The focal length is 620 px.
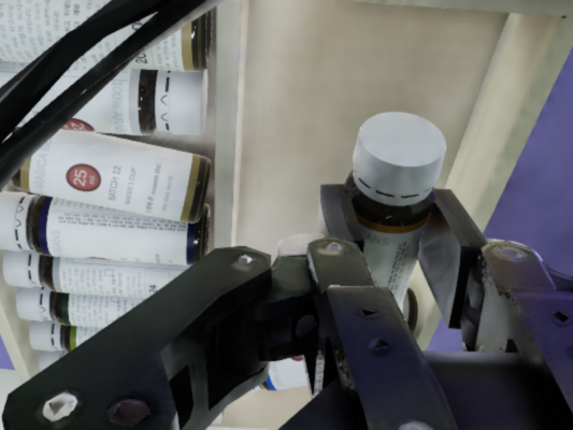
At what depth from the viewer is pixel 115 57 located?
6.7 cm

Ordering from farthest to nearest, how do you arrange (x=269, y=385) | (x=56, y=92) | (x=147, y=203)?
(x=269, y=385) → (x=147, y=203) → (x=56, y=92)

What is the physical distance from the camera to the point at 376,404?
0.079 meters

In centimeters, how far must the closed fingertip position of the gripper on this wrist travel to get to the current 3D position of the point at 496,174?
4.5

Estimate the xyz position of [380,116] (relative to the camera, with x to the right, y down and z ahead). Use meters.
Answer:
(0.024, -0.025, 0.155)

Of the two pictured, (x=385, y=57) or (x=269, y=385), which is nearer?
(x=385, y=57)

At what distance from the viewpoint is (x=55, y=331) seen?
10.65 inches

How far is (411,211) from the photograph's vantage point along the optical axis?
0.508ft

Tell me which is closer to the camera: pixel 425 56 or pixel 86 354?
pixel 86 354

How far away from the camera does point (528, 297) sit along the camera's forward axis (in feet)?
0.343

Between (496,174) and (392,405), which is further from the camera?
(496,174)

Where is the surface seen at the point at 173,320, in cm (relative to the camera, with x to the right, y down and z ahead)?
(-1.9, 1.8, 10.2)

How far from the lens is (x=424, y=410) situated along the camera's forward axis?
7.9 cm

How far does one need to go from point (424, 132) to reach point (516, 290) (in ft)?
0.185

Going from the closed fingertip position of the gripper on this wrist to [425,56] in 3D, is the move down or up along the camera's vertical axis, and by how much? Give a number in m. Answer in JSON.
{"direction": "up", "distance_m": 0.050}

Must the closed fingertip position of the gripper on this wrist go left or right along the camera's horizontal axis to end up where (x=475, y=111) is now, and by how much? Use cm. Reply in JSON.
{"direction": "right", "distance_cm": 3.6}

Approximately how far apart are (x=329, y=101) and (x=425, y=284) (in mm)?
93

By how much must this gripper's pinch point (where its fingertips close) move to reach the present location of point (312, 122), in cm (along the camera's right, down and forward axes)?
(-1.8, -3.3, 3.6)

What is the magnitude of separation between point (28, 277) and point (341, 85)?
140 millimetres

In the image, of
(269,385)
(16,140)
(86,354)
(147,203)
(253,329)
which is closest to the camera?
(16,140)

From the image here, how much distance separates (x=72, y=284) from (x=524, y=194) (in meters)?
0.177

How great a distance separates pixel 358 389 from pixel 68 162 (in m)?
0.144

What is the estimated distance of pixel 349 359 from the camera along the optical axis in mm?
88

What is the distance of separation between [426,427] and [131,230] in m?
0.163

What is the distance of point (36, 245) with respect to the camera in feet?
0.722

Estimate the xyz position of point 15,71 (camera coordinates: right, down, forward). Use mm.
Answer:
(-76, -41, 172)

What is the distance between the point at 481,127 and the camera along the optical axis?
0.657 ft
